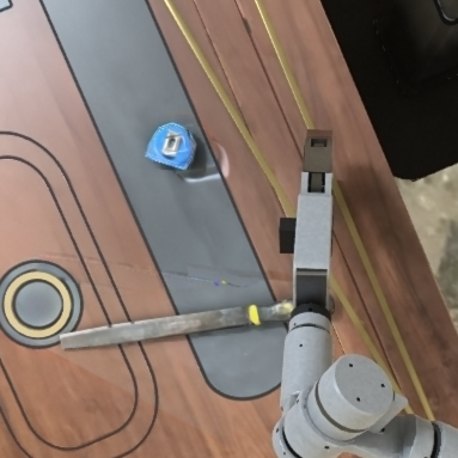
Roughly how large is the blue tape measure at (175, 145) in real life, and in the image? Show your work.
Physical size ≈ 6.0 cm
Edges: (152, 137), (194, 152)
Size in pixels = sqrt((194 - 152)^2 + (152 - 137)^2) = 45 px
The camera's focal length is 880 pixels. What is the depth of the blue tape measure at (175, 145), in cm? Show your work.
Distance = focal length * physical size / size in pixels = 880 * 6.0 / 45 = 117.3 cm
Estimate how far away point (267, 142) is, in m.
1.236
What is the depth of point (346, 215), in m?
1.243
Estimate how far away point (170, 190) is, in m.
1.235
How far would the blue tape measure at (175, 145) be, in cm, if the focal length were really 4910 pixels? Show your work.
Distance = focal length * physical size / size in pixels = 4910 * 6.0 / 45 = 654.7 cm
